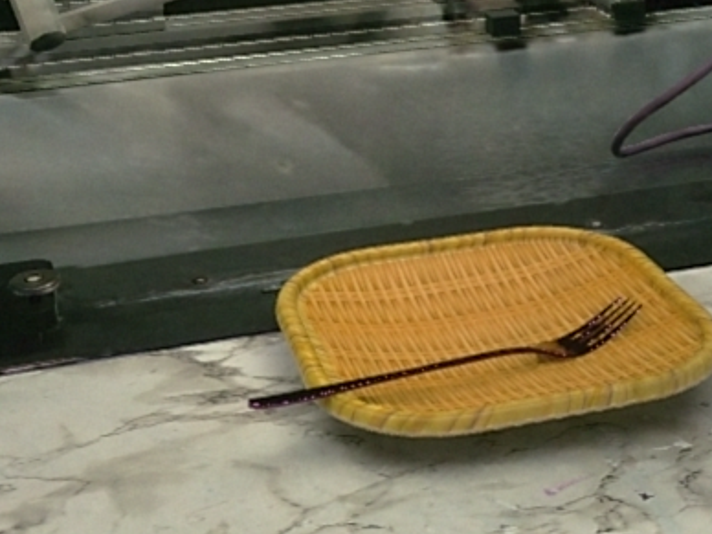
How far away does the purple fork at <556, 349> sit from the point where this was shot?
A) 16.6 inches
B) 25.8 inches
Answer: B
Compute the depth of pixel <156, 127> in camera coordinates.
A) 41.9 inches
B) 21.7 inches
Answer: A
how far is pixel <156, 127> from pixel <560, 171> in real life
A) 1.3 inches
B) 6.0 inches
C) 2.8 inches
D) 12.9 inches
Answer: D
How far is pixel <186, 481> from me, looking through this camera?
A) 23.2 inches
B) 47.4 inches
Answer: A
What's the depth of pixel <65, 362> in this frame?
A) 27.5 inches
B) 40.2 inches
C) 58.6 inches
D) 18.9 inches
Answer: A
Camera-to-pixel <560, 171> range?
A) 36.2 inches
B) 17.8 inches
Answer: A
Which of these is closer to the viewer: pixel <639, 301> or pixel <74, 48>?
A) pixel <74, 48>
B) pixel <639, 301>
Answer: B
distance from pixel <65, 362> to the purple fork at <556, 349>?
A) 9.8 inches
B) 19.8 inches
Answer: A
